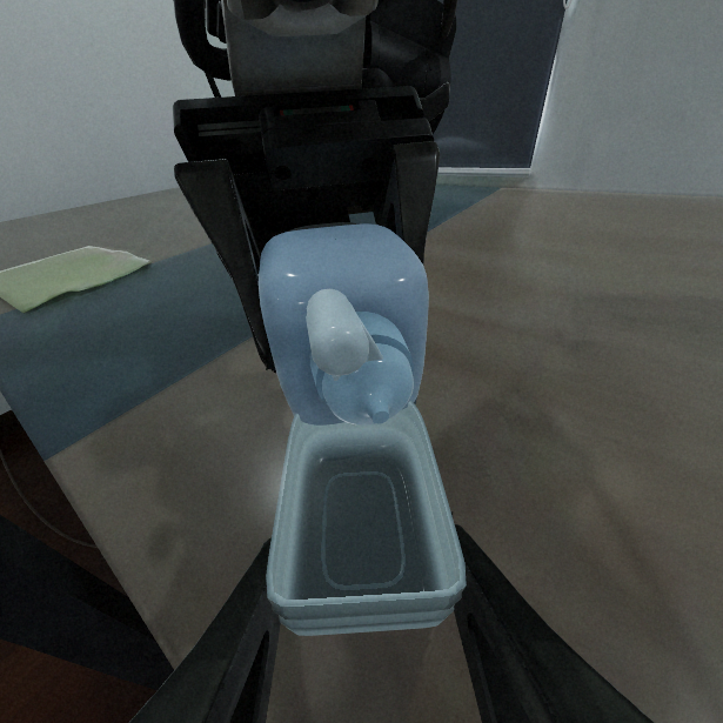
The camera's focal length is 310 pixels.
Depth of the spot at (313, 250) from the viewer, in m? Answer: approx. 0.10 m
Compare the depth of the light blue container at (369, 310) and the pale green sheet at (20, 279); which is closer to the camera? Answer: the light blue container
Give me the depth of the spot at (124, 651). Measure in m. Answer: approx. 0.41 m
